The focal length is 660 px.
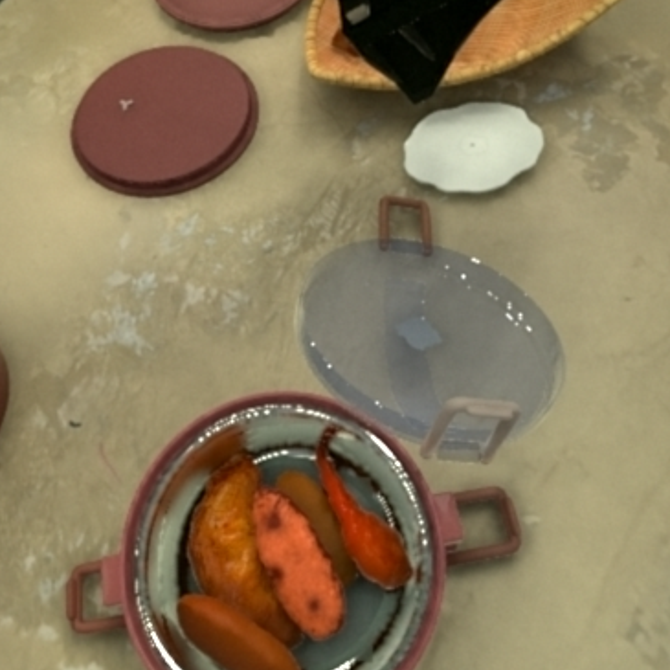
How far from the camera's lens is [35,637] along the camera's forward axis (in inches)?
13.48

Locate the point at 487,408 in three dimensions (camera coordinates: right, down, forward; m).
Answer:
(0.061, 0.029, 0.275)

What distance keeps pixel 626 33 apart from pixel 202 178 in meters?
0.333

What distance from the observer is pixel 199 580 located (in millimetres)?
327

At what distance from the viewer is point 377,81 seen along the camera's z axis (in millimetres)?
433

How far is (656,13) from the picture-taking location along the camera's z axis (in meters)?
0.496

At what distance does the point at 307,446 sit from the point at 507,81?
30.5 cm

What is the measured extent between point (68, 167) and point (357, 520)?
0.328 m

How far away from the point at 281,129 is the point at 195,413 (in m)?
0.218

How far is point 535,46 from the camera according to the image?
0.428 metres

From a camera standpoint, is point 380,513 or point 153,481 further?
point 380,513

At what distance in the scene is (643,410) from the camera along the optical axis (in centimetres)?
37.7

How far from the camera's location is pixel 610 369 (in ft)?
1.269

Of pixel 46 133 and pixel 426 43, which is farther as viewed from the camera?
pixel 46 133

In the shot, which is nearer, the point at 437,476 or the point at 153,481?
the point at 153,481

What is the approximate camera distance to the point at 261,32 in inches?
20.12

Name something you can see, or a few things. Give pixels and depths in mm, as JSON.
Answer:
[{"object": "clear lid", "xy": [487, 355], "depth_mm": 367}, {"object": "dusty red round lid", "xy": [162, 100], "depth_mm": 472}]

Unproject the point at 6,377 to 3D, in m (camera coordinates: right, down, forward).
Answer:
(-0.204, 0.026, 0.394)
